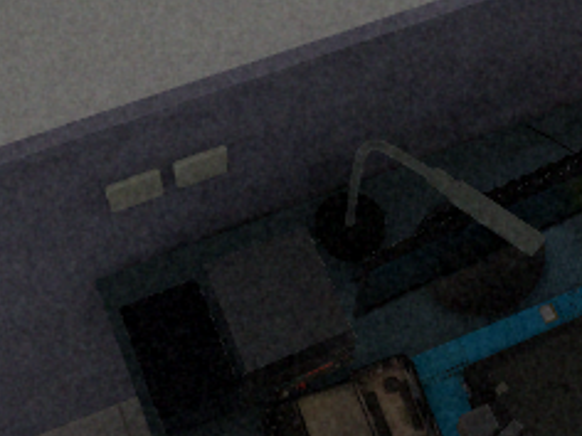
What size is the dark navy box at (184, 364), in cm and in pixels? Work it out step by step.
Physical span ≈ 21.6 cm
Edges: (156, 293), (207, 422)
Apparent span = sqrt((207 - 156)^2 + (422 - 293)^2) = 139 px
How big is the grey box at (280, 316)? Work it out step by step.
Physical span ≈ 23.3 cm
Edges: (254, 246), (306, 383)
Apparent span = sqrt((306 - 254)^2 + (383 - 246)^2) = 147 px
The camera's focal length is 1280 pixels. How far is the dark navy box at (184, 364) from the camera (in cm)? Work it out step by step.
Distance from the camera = focal length * physical span / apparent span = 1280 * 21.6 / 139 = 198.9 cm
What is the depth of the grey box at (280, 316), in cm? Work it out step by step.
Distance from the camera = focal length * physical span / apparent span = 1280 * 23.3 / 147 = 202.9 cm
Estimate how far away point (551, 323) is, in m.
2.143
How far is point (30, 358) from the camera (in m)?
2.299
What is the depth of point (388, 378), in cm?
205.3
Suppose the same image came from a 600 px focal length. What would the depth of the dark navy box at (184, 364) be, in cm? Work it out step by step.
Distance from the camera = focal length * physical span / apparent span = 600 * 21.6 / 139 = 93.2 cm
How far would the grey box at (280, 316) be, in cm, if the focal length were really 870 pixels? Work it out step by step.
Distance from the camera = focal length * physical span / apparent span = 870 * 23.3 / 147 = 137.9 cm
